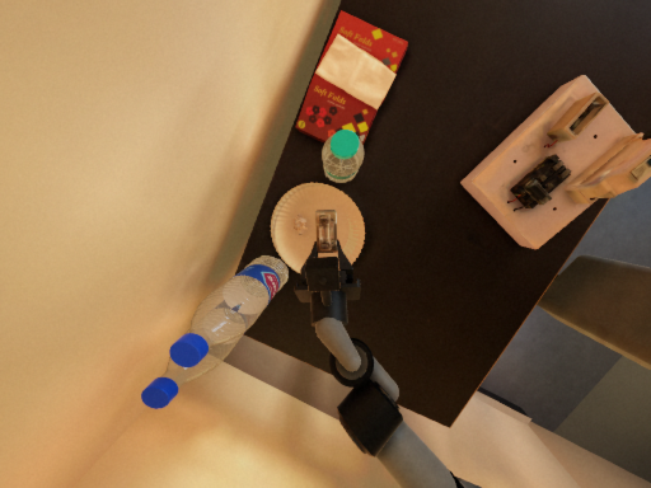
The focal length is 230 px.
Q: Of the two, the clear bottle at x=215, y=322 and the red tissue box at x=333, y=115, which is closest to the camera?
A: The clear bottle
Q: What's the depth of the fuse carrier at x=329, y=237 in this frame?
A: Around 16 inches
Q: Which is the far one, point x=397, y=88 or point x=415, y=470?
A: Point x=397, y=88
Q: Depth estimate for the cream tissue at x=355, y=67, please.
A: Around 16 inches
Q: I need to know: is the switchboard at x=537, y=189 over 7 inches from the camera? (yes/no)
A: Yes
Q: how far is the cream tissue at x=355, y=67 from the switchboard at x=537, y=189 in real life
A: Around 15 inches
